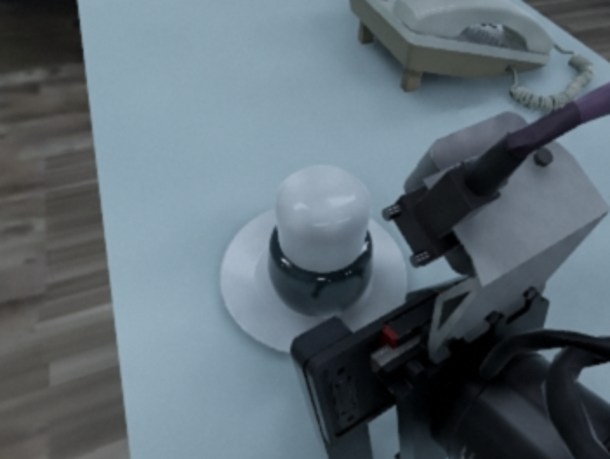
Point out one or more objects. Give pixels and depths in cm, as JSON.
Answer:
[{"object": "telephone handset", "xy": [445, 21], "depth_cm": 40.4}, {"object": "telephone cord", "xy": [562, 99], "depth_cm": 43.9}, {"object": "small dark pot", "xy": [338, 287], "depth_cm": 24.9}]

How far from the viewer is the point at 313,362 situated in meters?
0.14

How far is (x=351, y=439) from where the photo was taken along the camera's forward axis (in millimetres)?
175

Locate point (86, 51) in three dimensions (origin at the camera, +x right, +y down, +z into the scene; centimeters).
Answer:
(-24.5, -19.8, 50.9)

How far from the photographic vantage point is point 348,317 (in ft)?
0.92

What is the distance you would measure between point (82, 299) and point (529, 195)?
1.25 m

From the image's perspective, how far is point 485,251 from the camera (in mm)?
112

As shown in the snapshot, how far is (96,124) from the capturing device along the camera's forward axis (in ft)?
1.39

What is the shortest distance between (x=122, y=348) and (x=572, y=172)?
26.5cm

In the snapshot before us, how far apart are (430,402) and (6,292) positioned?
133.5 centimetres

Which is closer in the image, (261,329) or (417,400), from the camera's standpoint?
(417,400)

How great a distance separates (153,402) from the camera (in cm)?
24.7

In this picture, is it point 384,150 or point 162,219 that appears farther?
point 384,150

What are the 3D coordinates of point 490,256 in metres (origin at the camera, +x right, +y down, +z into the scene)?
(0.052, 0.008, 0.112)

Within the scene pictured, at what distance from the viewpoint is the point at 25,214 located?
135.8 cm

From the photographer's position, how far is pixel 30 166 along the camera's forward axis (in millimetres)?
1504

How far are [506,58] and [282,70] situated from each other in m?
0.25

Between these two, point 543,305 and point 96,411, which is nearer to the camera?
point 543,305
